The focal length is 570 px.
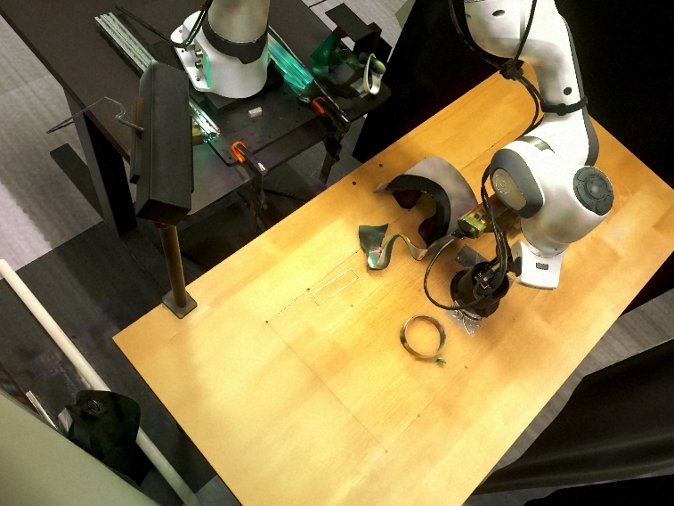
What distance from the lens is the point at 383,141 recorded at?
213.3cm

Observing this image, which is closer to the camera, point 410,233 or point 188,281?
point 410,233

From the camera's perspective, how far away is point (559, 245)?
865 mm

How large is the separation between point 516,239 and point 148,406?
1293 millimetres

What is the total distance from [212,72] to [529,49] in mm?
633

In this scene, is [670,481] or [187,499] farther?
[187,499]

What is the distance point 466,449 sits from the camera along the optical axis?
3.293 feet

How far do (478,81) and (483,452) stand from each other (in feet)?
3.625

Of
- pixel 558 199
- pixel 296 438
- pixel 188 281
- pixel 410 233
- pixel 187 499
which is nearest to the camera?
pixel 558 199

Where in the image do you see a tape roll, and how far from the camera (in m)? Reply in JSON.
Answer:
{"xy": [404, 328], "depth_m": 1.059}

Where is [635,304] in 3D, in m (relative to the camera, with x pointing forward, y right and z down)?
(1.808, 0.943, 0.162)

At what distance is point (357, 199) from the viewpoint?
1187 millimetres

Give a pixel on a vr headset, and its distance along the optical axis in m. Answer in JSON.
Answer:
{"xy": [424, 172], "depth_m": 1.169}

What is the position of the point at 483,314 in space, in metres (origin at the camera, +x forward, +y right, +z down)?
(1.122, 0.287, 0.122)

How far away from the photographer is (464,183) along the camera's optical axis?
115.1 cm

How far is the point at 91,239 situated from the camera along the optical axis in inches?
76.15

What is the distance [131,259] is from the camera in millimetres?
1931

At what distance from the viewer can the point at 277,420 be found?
96.1cm

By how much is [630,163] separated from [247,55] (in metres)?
0.947
